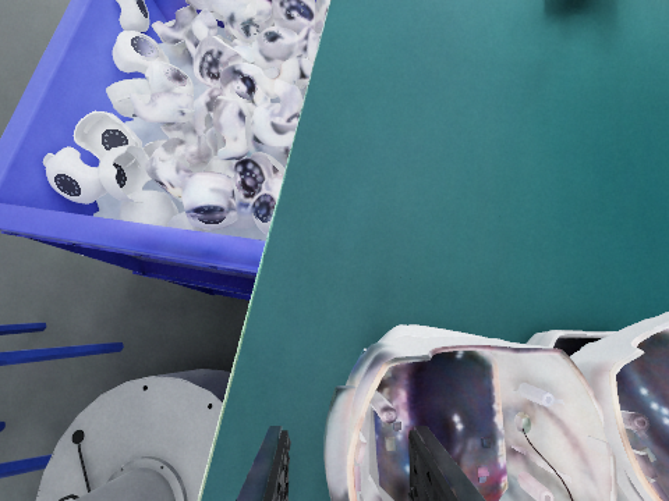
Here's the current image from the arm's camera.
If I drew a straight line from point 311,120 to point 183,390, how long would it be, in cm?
66.8 centimetres
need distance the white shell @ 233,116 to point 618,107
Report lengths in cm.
38.8 centimetres
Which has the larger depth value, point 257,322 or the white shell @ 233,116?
The white shell @ 233,116
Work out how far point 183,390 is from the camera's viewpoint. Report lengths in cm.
68.7 centimetres
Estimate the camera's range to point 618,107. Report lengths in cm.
23.9 centimetres
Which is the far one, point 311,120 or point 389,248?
Point 311,120
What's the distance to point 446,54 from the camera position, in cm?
27.0 centimetres
